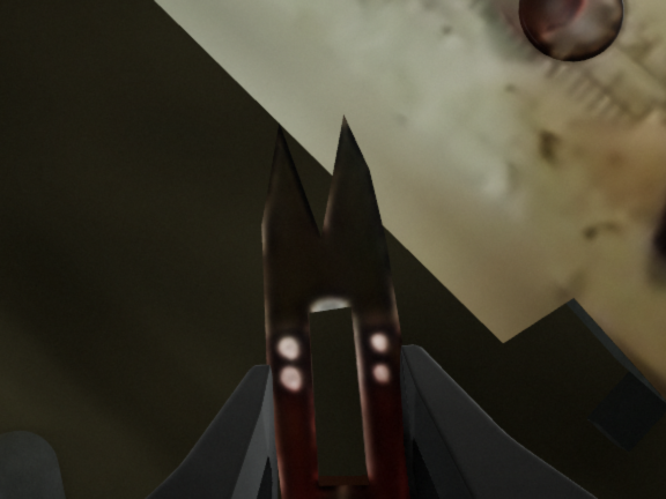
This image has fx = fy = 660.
d(the surface at (x=275, y=354), the thread snips located at (x=343, y=258)) ... 2.0 cm.
depth at the thread snips located at (x=343, y=258) ... 11.1 cm.
the surface at (x=512, y=475) camera depth ... 6.6 cm.
the surface at (x=304, y=288) depth (from camera) ... 11.1 cm.
farther from viewpoint the surface at (x=509, y=461) vs the surface at (x=377, y=441) ... The surface at (x=377, y=441).
the surface at (x=390, y=319) camera depth ... 11.1 cm.
distance camera to the surface at (x=435, y=473) ... 8.1 cm.
